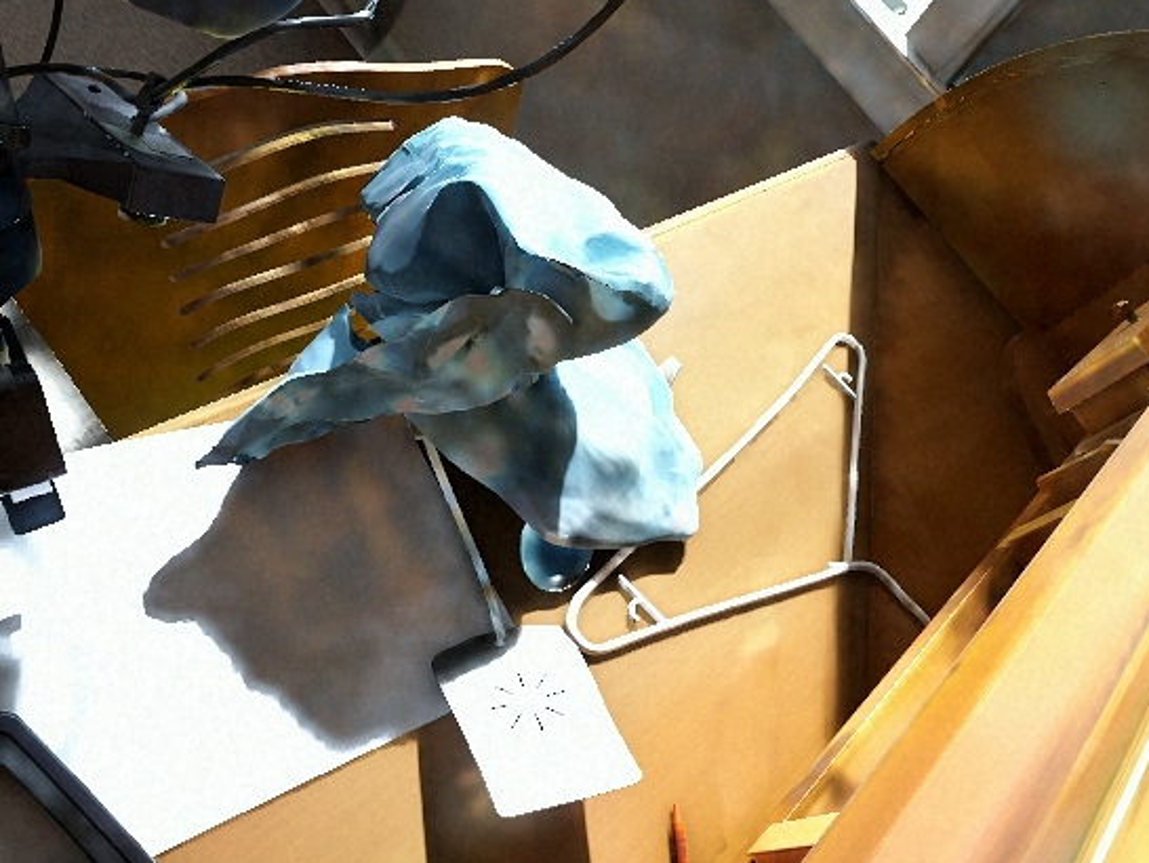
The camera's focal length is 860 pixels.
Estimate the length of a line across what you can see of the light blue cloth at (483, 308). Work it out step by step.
True size: about 21.2 cm
Edges: (452, 462), (518, 143)
Size in pixels = sqrt((518 - 452)^2 + (462 - 143)^2) = 326 px
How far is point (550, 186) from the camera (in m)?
0.54
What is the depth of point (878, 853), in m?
0.18
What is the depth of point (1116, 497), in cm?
28.5
